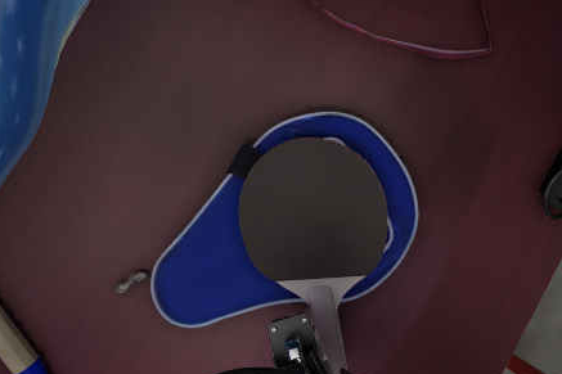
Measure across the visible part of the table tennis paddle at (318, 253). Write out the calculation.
Physical span ≈ 13.8 cm
Opposite edges: (277, 283), (386, 205)
Span in the image = √((386 − 277)² + (283 − 205)²) = 134 px
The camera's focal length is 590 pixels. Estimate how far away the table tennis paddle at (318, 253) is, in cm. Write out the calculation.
Depth = focal length × physical span ÷ span in the image = 590 × 13.8 ÷ 134 = 60.8 cm
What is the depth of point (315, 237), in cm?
59.8
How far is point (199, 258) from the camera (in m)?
0.605
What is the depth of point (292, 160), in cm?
59.2
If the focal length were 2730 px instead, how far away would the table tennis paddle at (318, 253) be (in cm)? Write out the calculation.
Depth = focal length × physical span ÷ span in the image = 2730 × 13.8 ÷ 134 = 281.1 cm
